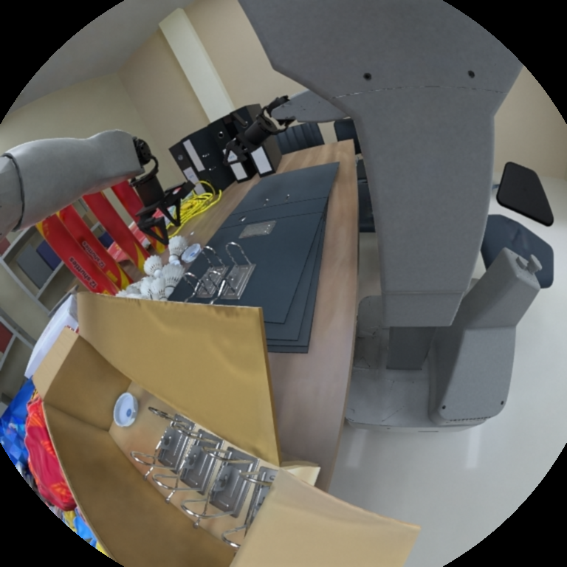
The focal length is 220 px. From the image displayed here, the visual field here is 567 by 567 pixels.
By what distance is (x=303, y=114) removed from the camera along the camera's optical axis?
401 millimetres

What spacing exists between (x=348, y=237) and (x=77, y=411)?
1.875ft

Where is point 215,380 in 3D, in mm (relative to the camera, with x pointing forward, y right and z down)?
(99, -33, 47)

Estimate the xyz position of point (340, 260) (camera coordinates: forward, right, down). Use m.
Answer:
(0.353, 0.092, -0.038)

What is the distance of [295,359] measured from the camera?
0.263m

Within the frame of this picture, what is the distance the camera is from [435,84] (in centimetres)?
11.0

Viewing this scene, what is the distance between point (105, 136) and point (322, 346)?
1.477ft

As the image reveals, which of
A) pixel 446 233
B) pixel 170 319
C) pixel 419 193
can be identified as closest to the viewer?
pixel 170 319

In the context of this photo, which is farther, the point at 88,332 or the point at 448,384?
the point at 448,384

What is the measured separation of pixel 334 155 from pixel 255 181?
12.84 inches

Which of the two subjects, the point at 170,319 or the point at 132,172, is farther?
the point at 132,172

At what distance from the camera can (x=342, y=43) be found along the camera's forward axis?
0.361 ft

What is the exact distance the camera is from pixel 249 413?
0.088m

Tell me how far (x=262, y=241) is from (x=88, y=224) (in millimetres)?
1993

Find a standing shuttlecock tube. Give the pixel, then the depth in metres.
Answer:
(49, 227), 0.298 metres

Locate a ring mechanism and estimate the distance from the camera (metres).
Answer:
(232, 488), 0.165 metres

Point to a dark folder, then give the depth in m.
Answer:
[301, 299], 0.315 m

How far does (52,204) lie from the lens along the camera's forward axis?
0.149 metres

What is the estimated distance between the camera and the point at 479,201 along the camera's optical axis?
0.175 m

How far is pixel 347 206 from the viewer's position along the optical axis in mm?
458
